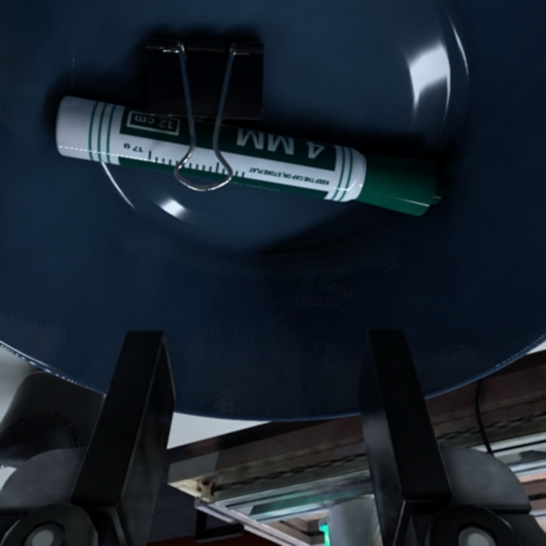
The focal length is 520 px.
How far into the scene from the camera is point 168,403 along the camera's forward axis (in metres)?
0.107

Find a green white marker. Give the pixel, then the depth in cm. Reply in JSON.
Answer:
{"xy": [256, 163], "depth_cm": 15.7}

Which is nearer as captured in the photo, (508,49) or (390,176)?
(508,49)

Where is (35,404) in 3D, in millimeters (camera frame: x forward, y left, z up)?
(279, 127, -70)

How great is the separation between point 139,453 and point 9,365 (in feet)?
0.838

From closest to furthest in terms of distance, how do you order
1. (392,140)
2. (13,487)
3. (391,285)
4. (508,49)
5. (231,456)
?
(13,487)
(508,49)
(392,140)
(391,285)
(231,456)

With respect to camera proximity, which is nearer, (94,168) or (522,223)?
(522,223)

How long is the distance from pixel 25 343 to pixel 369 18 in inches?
5.48

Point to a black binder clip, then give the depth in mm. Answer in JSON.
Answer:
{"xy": [206, 98], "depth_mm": 147}

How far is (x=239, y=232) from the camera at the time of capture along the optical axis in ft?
0.678

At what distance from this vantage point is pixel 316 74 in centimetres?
15.7

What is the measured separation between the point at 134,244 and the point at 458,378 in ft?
0.403

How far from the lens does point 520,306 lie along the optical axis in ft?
0.507

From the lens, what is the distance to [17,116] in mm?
144

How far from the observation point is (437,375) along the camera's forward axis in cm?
17.5

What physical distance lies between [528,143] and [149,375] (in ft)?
0.379

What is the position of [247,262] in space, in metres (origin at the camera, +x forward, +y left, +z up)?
(0.212, 0.011, 0.004)

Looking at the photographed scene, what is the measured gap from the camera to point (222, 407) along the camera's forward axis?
0.634 ft

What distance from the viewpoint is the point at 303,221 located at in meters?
0.201
